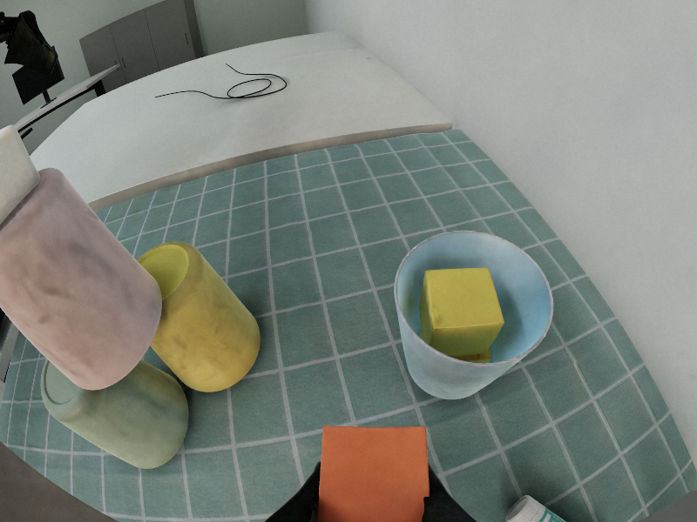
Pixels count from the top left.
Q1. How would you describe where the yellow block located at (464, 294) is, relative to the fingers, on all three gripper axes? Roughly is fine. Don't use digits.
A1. Two inches to the right / three inches up / two inches forward.

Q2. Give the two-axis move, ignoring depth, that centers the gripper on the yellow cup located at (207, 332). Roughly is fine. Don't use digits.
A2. Four inches to the left / two inches up.

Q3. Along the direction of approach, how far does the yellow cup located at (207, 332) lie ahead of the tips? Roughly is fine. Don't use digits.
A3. Two inches.

